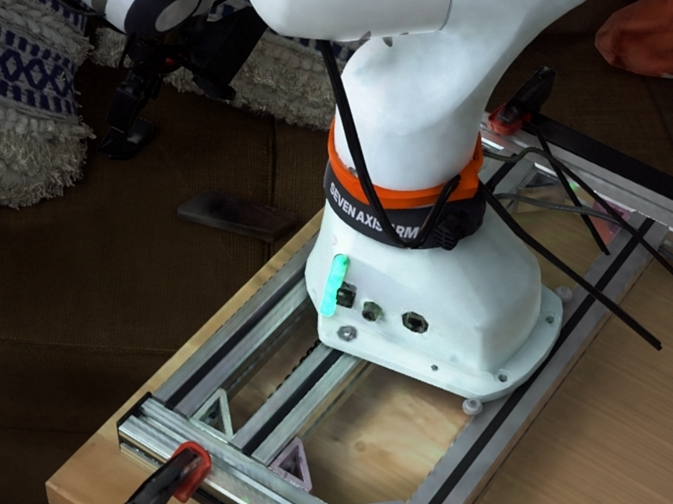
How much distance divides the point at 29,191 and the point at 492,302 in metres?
0.731

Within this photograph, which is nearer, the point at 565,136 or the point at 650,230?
the point at 650,230

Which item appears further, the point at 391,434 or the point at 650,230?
the point at 650,230

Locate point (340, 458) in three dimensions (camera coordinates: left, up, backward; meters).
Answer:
(-0.003, -0.166, -1.083)

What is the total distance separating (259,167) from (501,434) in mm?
715

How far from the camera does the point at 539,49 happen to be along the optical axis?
6.270 ft

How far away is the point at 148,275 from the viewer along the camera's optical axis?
1.550 m

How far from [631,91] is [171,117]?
63.0 cm

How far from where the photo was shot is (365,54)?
1004 millimetres

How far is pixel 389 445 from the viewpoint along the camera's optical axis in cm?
109.4

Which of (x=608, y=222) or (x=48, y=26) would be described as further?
(x=48, y=26)

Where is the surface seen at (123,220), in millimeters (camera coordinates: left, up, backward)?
(254, 37, -1603)

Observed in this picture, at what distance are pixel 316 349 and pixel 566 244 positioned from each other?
0.294 metres

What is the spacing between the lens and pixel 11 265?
1542 mm

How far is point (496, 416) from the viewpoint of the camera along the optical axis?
42.22 inches

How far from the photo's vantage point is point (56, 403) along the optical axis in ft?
5.049

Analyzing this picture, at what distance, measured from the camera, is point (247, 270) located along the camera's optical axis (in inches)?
61.77
